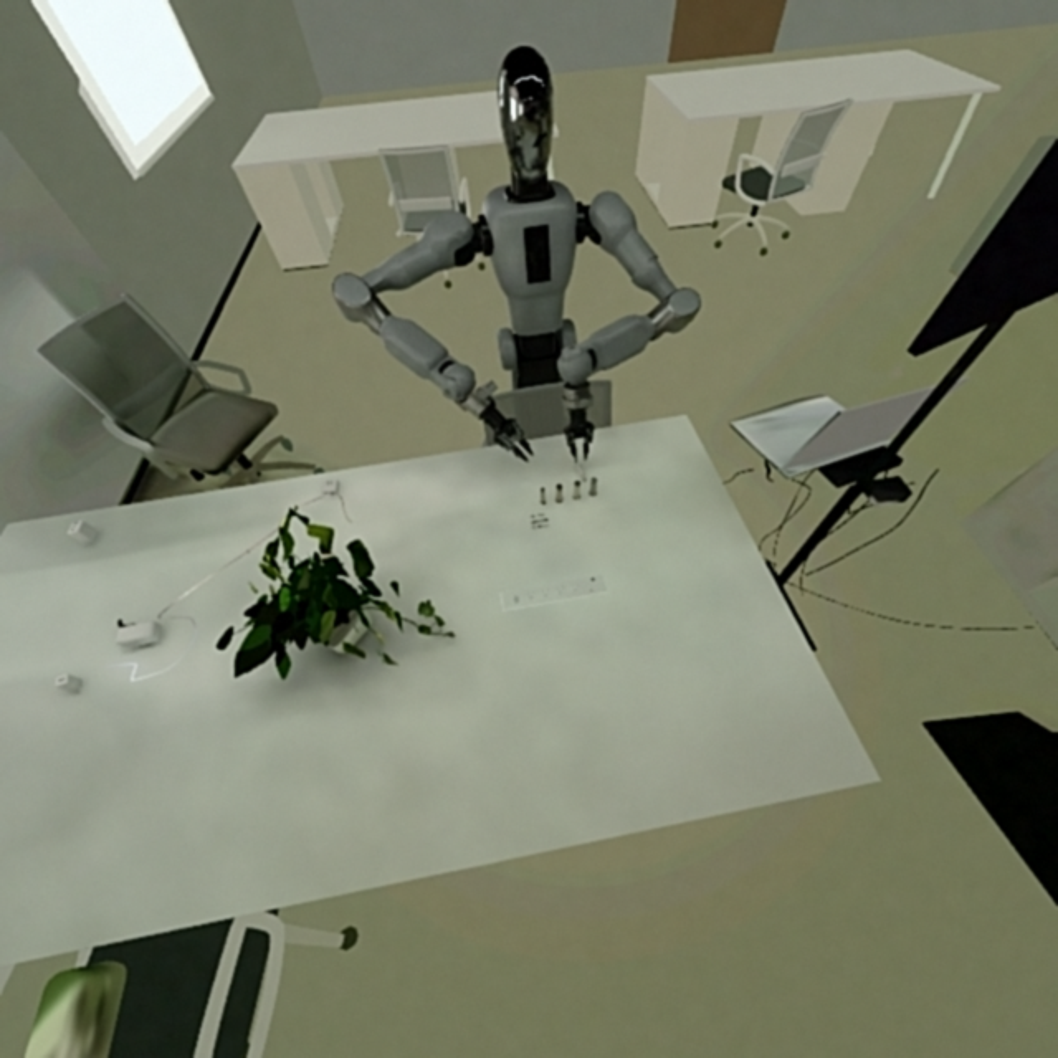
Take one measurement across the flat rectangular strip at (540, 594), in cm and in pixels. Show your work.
True size ≈ 29.4 cm
Edges: (501, 602), (606, 583)
Size in pixels = √((606 - 501)² + (602 - 583)²) = 107 px
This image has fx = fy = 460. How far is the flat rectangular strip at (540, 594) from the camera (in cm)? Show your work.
Distance = focal length · true size / size in pixels = 460 · 29.4 / 107 = 126.4 cm
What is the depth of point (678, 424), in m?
1.611
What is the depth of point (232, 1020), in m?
1.053
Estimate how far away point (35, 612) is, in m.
1.314
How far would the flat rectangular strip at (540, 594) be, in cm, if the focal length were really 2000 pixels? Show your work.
Distance = focal length · true size / size in pixels = 2000 · 29.4 / 107 = 549.5 cm
